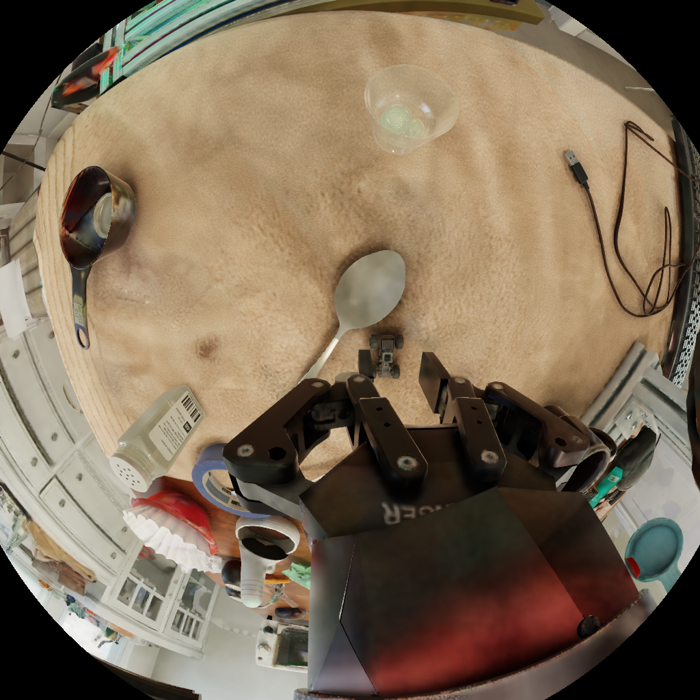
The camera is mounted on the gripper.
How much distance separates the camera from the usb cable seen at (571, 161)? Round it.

14cm

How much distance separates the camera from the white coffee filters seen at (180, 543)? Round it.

31cm

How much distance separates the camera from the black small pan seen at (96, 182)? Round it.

14cm

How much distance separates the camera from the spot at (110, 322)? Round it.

21cm

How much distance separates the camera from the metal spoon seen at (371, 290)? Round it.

20cm

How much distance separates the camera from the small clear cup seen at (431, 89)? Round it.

11cm

